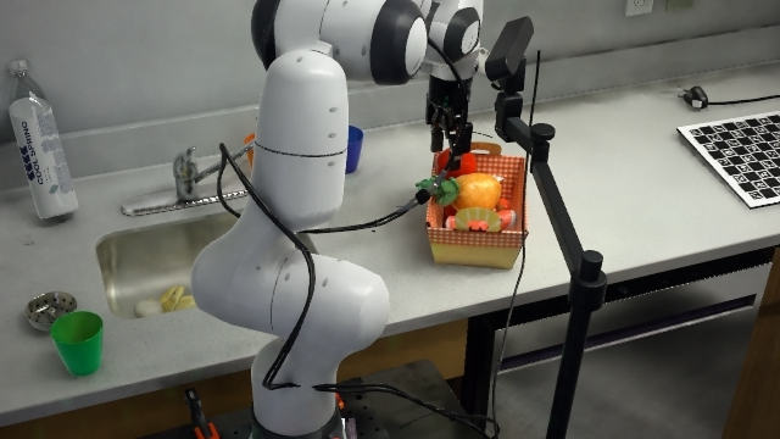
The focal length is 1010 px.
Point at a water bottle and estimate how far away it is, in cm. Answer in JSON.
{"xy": [53, 160], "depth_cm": 187.2}
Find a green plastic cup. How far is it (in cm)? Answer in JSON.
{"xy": [72, 329], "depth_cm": 158.8}
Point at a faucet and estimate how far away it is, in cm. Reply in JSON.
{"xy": [183, 167], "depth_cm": 191.9}
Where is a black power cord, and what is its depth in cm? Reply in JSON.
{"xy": [689, 98], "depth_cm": 234.9}
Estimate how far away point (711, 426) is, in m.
2.207
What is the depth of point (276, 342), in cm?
132.3
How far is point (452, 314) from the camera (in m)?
1.736
